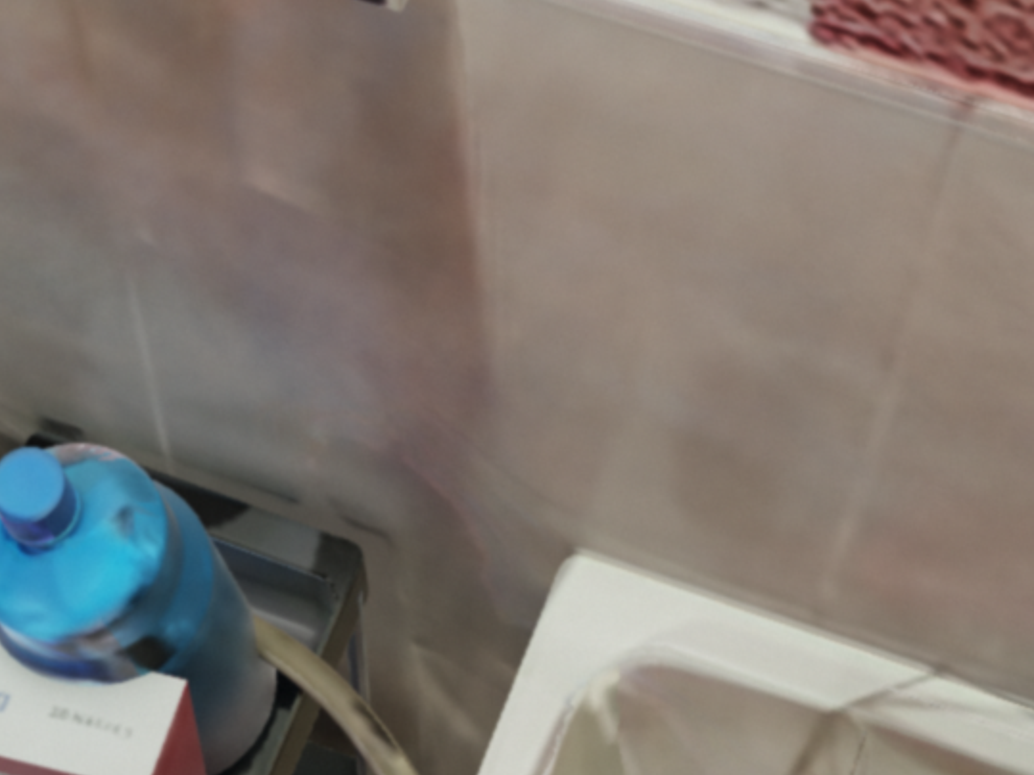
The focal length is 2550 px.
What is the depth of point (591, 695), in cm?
111.7
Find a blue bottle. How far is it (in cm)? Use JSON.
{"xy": [125, 624], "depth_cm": 98.1}
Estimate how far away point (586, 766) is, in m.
1.160
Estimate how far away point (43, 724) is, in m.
1.001
